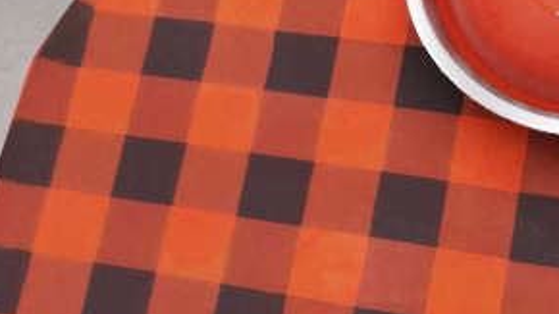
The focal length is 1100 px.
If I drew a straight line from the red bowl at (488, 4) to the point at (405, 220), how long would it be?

139 mm.

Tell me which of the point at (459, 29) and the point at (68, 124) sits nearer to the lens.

The point at (459, 29).

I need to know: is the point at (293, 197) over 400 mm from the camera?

Yes.

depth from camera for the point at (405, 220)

638 mm.

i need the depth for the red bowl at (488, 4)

571 mm.

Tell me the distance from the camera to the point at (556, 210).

622 mm.

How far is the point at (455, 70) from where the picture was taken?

577 mm.

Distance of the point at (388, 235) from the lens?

638 mm.

